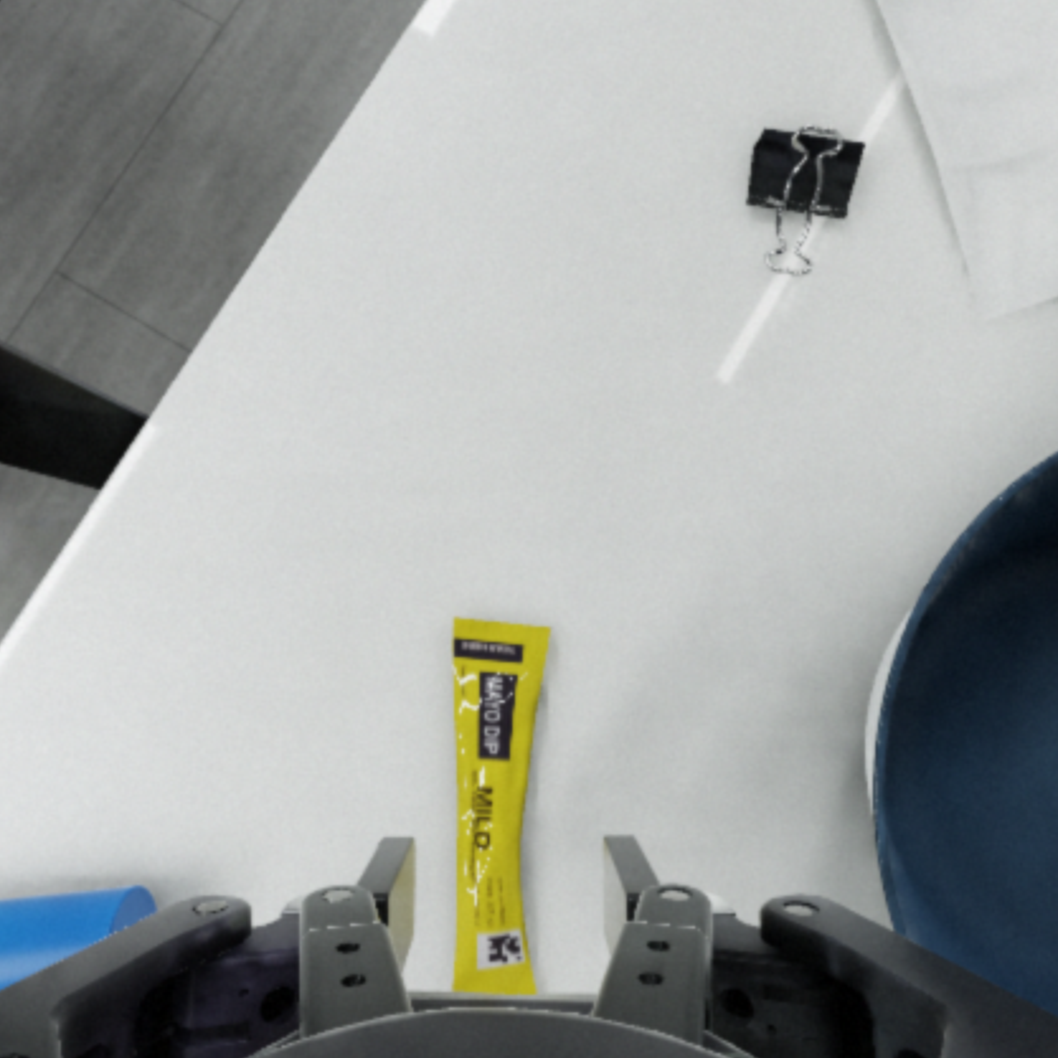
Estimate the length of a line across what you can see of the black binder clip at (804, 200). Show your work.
Physical size ≈ 3.1 cm
Endpoints: (748, 185), (847, 212)
Size in pixels = √((847 - 748)² + (212 - 185)²) = 103 px
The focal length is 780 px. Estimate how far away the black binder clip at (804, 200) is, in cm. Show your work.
Depth = focal length · physical size / size in pixels = 780 · 3.1 / 103 = 23.5 cm
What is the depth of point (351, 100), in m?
1.151
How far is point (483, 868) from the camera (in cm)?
21.5
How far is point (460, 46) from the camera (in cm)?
24.8
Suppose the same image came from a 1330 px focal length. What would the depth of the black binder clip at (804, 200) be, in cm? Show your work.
Depth = focal length · physical size / size in pixels = 1330 · 3.1 / 103 = 40.0 cm
